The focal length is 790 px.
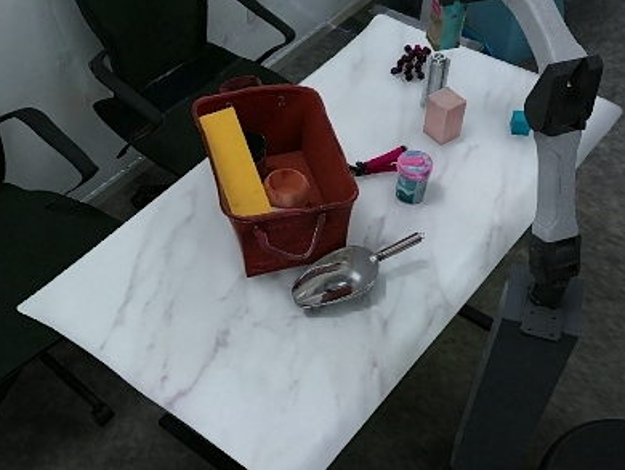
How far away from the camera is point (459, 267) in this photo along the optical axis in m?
1.54

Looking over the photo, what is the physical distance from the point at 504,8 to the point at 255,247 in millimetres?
2072

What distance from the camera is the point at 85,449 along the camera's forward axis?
2.04 metres

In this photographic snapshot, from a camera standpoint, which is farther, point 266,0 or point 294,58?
point 294,58

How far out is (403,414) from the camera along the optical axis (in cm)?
212.5

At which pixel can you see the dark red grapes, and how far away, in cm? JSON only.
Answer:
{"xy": [414, 53], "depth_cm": 195.9}

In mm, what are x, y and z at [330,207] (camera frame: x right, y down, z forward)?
(33, -48, 1408)

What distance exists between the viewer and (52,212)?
201.3 cm

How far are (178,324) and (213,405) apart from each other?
182 mm

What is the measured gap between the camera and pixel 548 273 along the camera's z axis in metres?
1.43

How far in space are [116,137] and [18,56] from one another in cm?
50.9

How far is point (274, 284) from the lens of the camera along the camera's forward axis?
1496mm

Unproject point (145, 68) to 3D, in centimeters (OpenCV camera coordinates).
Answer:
(-48.2, -48.0, 228.5)

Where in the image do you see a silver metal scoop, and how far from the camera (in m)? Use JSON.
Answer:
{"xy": [353, 268], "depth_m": 1.512}

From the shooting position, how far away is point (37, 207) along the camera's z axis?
6.640ft

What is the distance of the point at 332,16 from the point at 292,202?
6.514ft

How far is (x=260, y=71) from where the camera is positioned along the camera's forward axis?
244.0 cm

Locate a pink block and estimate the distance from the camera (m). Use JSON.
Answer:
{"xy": [446, 129], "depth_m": 1.744}

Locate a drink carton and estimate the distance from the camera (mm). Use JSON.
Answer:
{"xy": [447, 37], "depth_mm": 1634}

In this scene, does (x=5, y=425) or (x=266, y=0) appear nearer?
(x=5, y=425)
